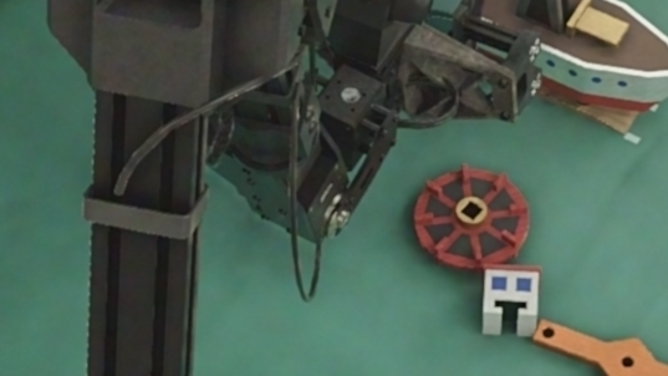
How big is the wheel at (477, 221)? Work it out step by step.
Actual span ≈ 6.8 cm
Opposite edges: (415, 207), (527, 232)
Span in the image = √((527 - 415)² + (232 - 207)²) = 115 px
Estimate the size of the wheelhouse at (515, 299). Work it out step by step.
Actual span ≈ 3.0 cm
Opposite edges: (484, 298), (537, 301)
Span in the image = √((537 - 484)² + (301 - 298)²) = 53 px
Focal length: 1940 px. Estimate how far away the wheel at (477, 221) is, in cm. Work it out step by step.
Distance = focal length · actual span / span in the image = 1940 · 6.8 / 115 = 114.7 cm
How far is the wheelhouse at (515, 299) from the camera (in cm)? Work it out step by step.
Distance = focal length · actual span / span in the image = 1940 · 3.0 / 53 = 109.8 cm
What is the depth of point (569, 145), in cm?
119.8
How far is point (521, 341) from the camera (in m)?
1.113
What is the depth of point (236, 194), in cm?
117.2
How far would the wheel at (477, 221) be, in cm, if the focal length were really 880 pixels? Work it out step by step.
Distance = focal length · actual span / span in the image = 880 · 6.8 / 115 = 52.0 cm
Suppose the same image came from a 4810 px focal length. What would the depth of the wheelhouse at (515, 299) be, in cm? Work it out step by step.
Distance = focal length · actual span / span in the image = 4810 · 3.0 / 53 = 272.3 cm
